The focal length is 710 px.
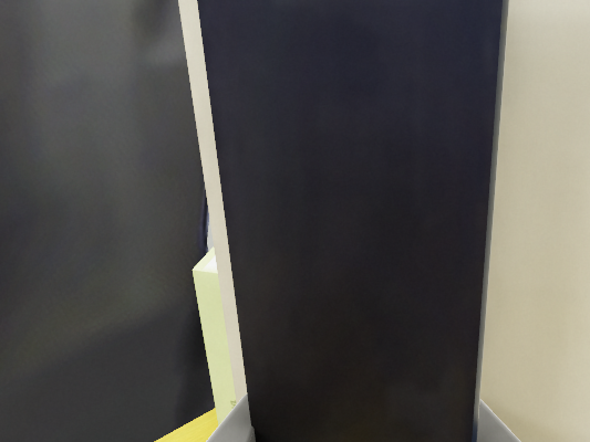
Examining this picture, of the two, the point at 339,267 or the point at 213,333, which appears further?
the point at 213,333

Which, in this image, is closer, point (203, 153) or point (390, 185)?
point (390, 185)

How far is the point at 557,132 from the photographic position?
0.10 metres

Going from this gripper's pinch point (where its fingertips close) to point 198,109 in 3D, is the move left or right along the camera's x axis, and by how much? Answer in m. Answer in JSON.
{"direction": "left", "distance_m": 0.025}

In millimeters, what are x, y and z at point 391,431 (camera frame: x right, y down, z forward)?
(12, 26, 87)

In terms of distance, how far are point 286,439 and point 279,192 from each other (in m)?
0.04

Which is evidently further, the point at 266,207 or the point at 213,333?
the point at 213,333

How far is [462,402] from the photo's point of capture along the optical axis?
0.08 meters

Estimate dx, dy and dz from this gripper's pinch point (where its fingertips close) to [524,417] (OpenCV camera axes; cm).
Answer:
(3.0, 0.3, 1.1)

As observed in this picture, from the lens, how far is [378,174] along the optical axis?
0.232 ft

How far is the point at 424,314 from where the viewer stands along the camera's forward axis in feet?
0.25

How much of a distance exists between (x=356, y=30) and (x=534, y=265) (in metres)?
0.06

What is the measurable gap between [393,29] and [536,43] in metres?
0.04

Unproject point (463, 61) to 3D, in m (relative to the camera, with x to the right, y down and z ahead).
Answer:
(0.015, -0.014, 0.063)

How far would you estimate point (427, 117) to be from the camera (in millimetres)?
66

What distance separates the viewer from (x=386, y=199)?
0.236ft

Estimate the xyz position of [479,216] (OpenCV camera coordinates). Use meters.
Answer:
(0.018, 0.000, 0.069)

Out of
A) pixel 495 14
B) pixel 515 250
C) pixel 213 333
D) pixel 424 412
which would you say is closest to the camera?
pixel 495 14

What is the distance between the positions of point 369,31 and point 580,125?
4.5 centimetres

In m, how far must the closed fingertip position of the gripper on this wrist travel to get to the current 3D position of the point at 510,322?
0.03

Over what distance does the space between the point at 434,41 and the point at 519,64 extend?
36mm

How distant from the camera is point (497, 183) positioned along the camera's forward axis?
10.3 cm

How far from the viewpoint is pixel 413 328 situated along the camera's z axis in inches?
3.08

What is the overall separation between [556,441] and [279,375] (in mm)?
61

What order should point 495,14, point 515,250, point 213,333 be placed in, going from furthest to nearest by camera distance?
point 213,333, point 515,250, point 495,14

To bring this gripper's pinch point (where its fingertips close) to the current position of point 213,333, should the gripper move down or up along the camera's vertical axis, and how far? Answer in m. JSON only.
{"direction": "down", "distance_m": 0.068}

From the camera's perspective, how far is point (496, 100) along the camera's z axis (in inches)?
2.52
